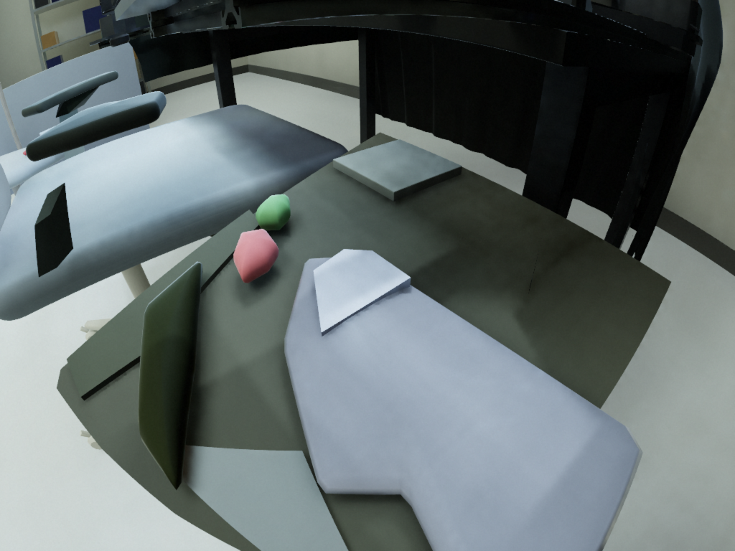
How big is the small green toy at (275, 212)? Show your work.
Real size ≈ 3.2 cm
Edges: (256, 212), (290, 212)
Size in pixels = 290 - 256 = 34 px
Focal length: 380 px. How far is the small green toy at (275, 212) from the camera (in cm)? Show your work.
Depth = focal length * real size / size in pixels = 380 * 3.2 / 34 = 35.8 cm
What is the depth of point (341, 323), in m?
0.232
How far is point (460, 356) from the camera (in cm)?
21.2
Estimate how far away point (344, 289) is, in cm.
25.1
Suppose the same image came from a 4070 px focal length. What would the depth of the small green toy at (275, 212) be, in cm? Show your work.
Depth = focal length * real size / size in pixels = 4070 * 3.2 / 34 = 383.1 cm
